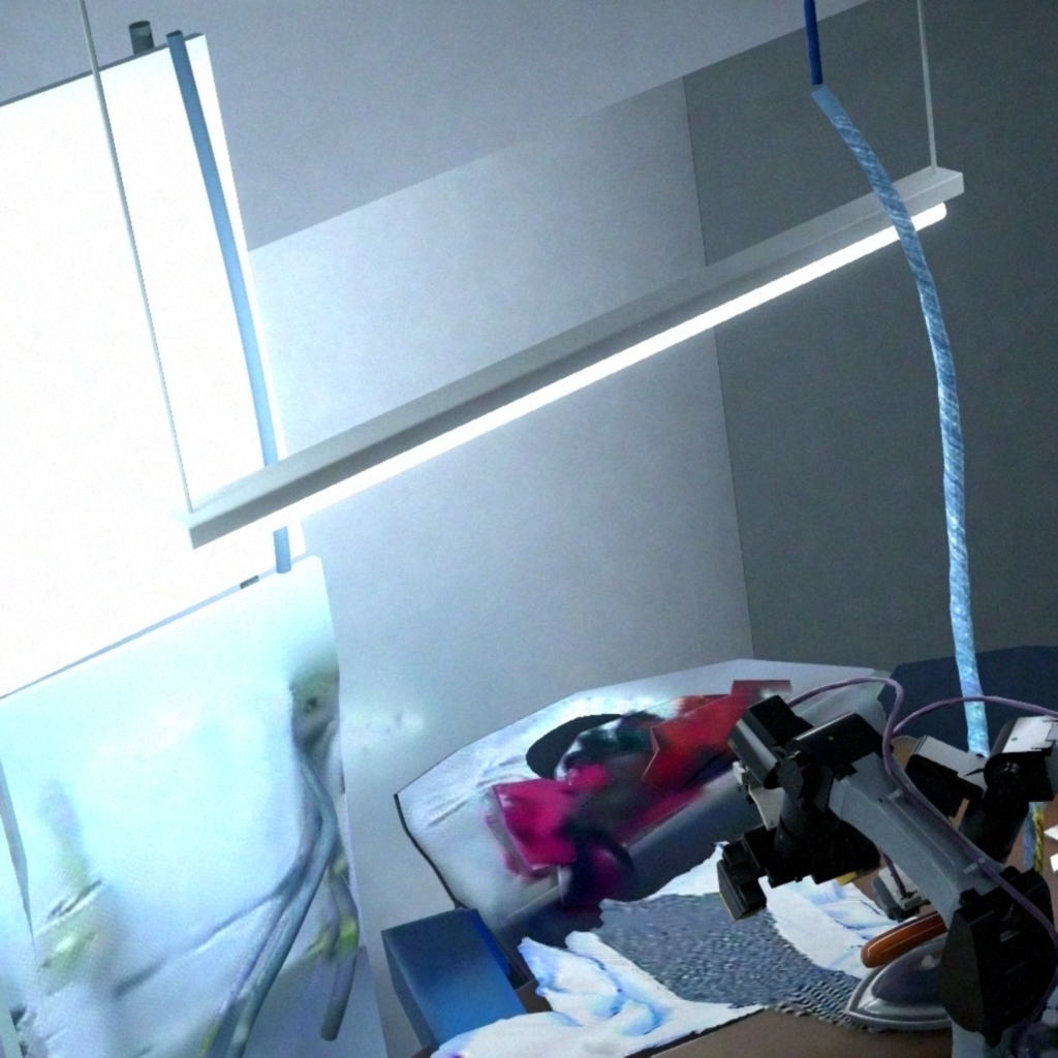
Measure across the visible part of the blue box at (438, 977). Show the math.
True span ~ 13.1 cm
Endpoints: (397, 995), (501, 952)
Apparent span = sqrt((501 - 397)**2 + (995 - 952)**2) = 113 px
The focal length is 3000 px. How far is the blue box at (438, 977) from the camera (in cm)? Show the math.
Depth = focal length * true span / apparent span = 3000 * 13.1 / 113 = 347.8 cm
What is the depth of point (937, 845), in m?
2.627
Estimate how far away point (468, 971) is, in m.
3.372
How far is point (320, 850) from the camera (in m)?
3.432
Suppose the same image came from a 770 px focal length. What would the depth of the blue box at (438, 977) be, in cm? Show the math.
Depth = focal length * true span / apparent span = 770 * 13.1 / 113 = 89.3 cm
